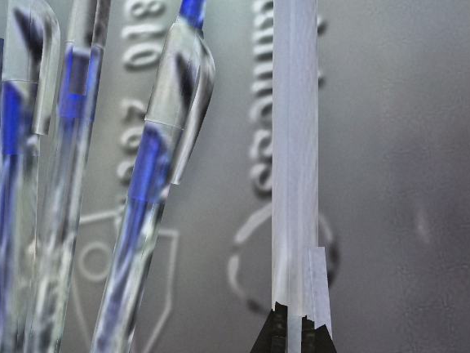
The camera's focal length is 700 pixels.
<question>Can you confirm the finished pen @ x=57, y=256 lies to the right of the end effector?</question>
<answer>No</answer>
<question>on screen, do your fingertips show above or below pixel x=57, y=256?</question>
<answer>Below</answer>
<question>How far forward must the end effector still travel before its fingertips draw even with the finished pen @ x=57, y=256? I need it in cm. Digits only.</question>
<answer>3.0</answer>
